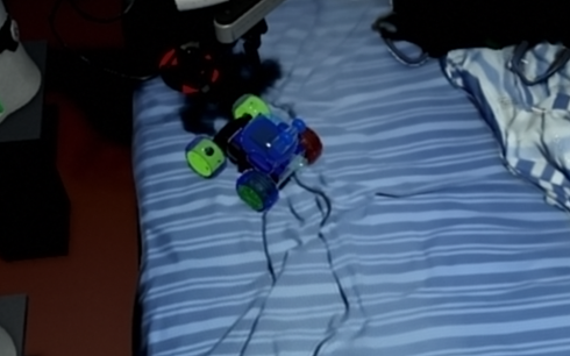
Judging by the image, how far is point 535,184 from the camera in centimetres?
111.8

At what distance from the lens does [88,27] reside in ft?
6.372

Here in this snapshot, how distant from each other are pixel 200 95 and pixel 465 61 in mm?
460

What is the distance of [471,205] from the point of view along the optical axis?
1.099 metres

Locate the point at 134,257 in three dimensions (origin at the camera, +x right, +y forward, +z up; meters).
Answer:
(-0.320, 1.525, -0.170)

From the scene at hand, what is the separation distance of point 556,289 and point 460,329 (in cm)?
16.2

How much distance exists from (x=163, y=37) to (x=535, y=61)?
655mm

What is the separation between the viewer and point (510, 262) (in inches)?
40.80

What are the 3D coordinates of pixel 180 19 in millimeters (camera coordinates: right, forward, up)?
(-189, 1313, 290)

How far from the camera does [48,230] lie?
1432 millimetres

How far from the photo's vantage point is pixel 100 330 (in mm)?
1425

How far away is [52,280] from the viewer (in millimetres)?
1489

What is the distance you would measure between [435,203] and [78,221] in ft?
2.745

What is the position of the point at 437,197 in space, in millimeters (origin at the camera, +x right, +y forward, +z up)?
(241, 1110, -30)

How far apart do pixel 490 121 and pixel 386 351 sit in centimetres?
44.4

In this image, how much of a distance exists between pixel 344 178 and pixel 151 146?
0.318 m

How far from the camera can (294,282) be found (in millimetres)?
1013

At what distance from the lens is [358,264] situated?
103.6 centimetres
